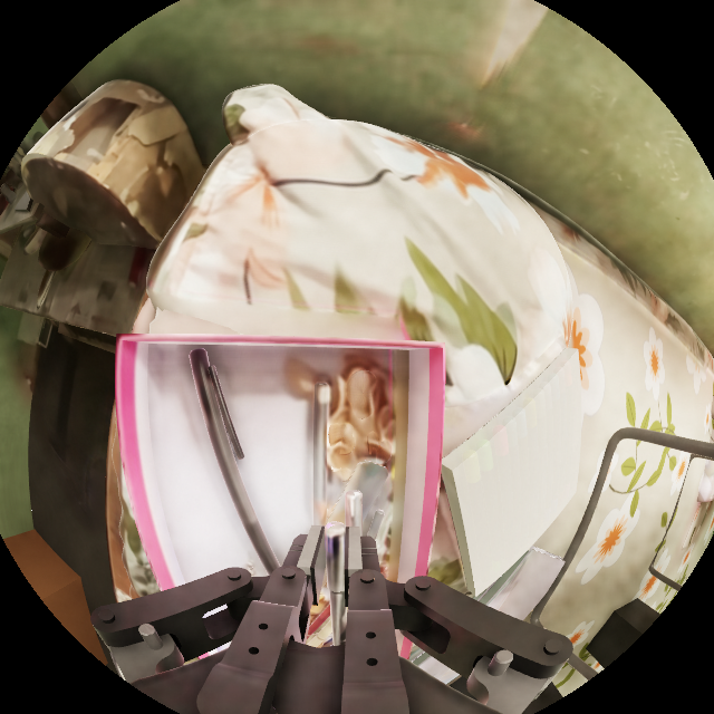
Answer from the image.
The spot at pixel x=151, y=397 sits deeper in the scene than the spot at pixel x=141, y=495, by 2.5 cm.
In camera coordinates, the grey pen at x=200, y=363 has a depth of 11.9 cm.
Of the spot at pixel x=243, y=573 and the spot at pixel x=194, y=370, the more remote from the camera is the spot at pixel x=194, y=370.
From the lens, the spot at pixel x=397, y=405 is about 15.6 cm away.
The spot at pixel x=307, y=586 sits 7.1 cm from the camera.
